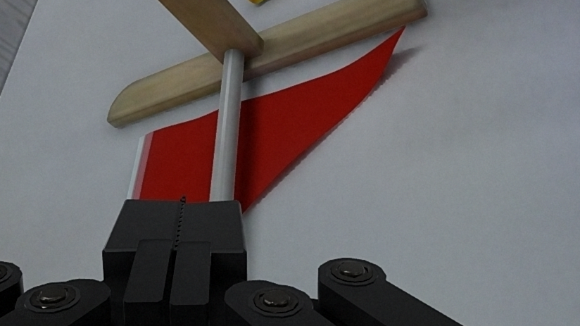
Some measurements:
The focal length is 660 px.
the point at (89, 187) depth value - 44.2 cm
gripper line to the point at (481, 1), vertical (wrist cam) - 1.4 cm up
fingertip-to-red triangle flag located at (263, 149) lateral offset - 2.8 cm to the right
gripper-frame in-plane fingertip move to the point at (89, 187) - 8.3 cm to the left, 11.6 cm down
